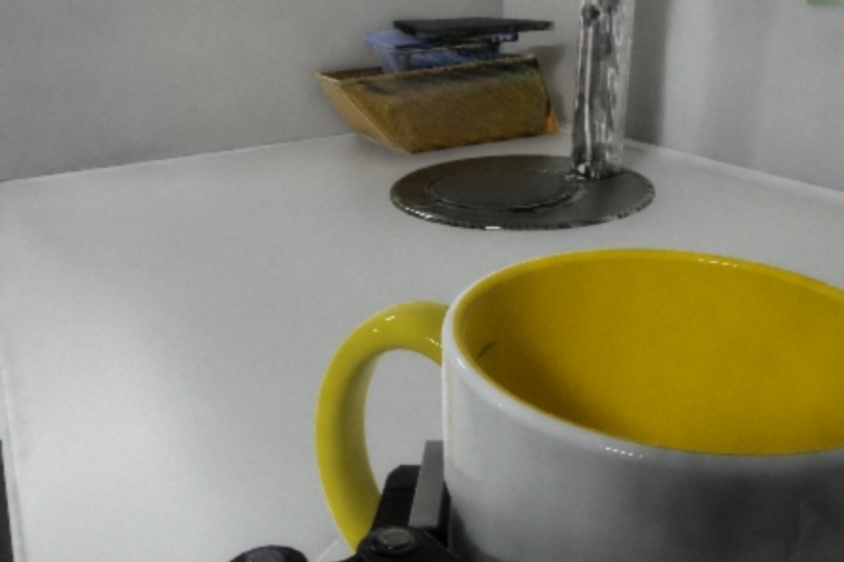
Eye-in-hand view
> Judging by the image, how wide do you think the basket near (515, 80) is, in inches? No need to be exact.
3 in
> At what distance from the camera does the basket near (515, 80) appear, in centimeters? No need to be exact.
74 cm
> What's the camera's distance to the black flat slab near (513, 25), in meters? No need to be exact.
0.73 m
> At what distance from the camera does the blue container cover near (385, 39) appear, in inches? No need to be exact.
28 in
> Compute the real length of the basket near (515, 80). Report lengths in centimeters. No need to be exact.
22 cm
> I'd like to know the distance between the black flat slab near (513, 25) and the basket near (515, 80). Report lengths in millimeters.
52 mm
